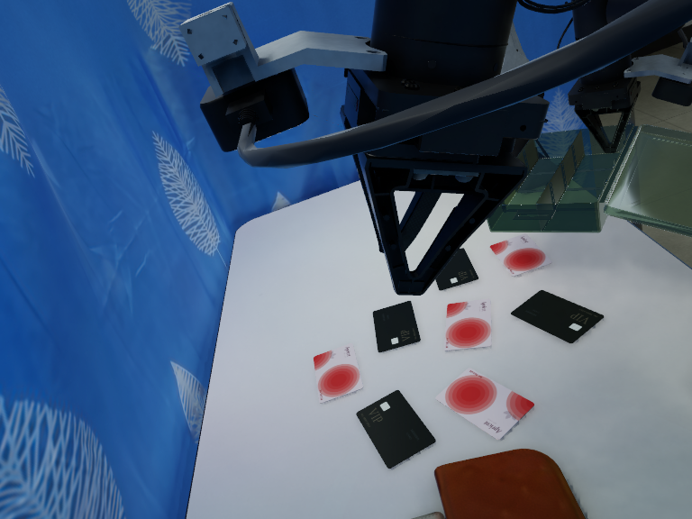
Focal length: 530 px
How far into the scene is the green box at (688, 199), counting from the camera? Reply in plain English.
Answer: The image puts the green box at (688, 199) at a depth of 22.3 inches.
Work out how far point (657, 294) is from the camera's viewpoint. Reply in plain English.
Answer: The estimated depth of point (657, 294) from the camera is 23.2 inches.
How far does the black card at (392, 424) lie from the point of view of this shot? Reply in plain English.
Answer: The range from the camera to the black card at (392, 424) is 21.9 inches.
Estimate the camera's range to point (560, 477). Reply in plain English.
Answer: Point (560, 477) lies at roughly 17.2 inches from the camera.
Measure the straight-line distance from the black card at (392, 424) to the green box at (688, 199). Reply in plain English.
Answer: A straight line from the black card at (392, 424) to the green box at (688, 199) would be 15.3 inches long.
